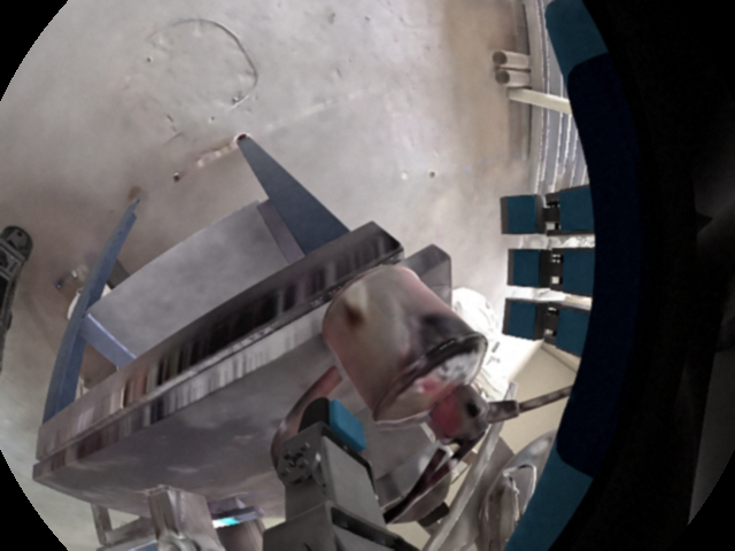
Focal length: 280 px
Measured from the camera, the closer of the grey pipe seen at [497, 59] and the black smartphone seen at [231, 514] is the black smartphone.
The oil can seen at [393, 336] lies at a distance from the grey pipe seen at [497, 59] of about 192.1cm.
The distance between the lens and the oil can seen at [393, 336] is 13.2cm.
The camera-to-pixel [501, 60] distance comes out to 125.0cm.
